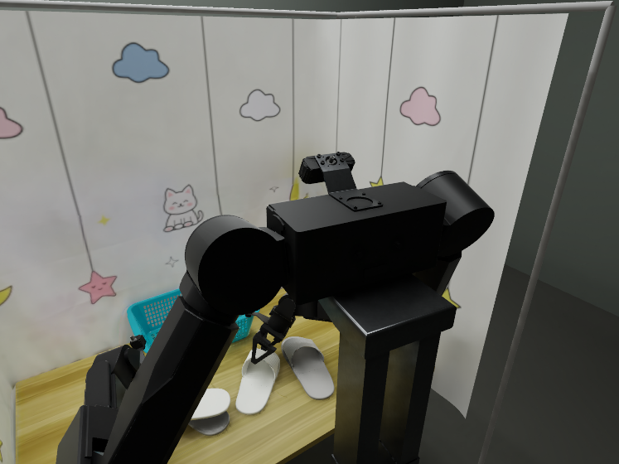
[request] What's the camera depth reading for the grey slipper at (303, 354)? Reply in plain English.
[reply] Close to 122.9 centimetres.
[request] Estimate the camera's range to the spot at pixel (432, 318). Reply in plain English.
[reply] Approximately 58.4 centimetres.
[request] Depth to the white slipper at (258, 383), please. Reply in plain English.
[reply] I'd say 112.6 centimetres.
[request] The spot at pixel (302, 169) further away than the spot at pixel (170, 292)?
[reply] no
